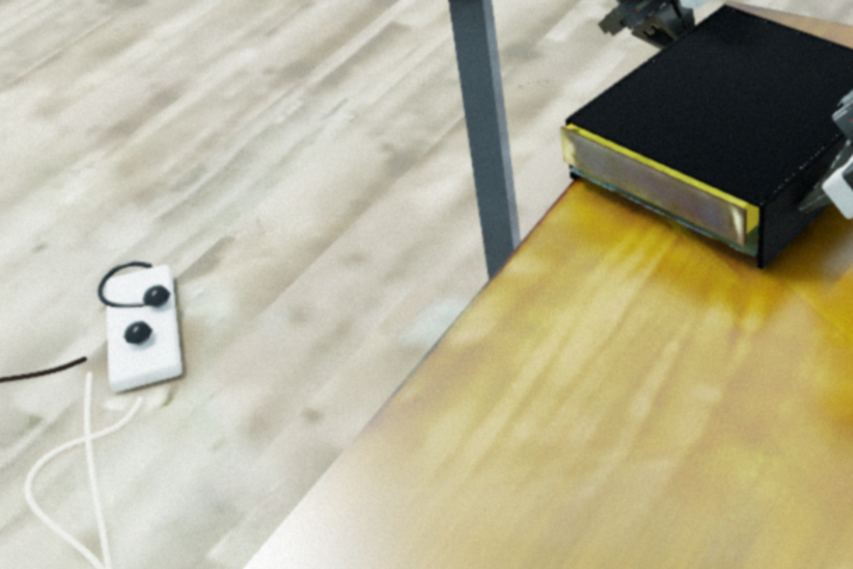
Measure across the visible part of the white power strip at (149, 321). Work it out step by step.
True span: about 11.1 cm
Edges: (108, 328), (176, 318)
Span in the image = sqrt((176 - 108)^2 + (328 - 318)^2) = 69 px
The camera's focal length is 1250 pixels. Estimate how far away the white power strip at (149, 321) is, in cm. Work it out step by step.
Depth = focal length * true span / span in the image = 1250 * 11.1 / 69 = 201.1 cm
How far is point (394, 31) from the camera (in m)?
2.828
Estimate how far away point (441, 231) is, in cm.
225.5
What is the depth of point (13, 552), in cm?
176.0
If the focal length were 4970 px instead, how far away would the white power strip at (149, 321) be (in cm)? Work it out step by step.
Depth = focal length * true span / span in the image = 4970 * 11.1 / 69 = 799.5 cm
